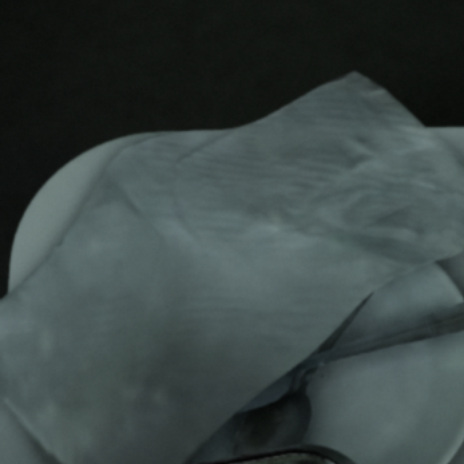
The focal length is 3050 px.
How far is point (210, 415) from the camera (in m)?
1.59
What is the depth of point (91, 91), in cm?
255.6
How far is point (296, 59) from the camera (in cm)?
255.9
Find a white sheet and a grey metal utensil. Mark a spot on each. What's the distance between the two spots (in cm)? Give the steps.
White sheet: at (177, 207), depth ≈ 164.8 cm
Grey metal utensil: at (452, 316), depth ≈ 161.7 cm
Difference across the image ≈ 16.0 cm
Depth difference = 164.8 - 161.7 = 3.1 cm
Total distance = √(difference across the image² + depth difference²) = √(16.0² + 3.1²) = 16.3 cm
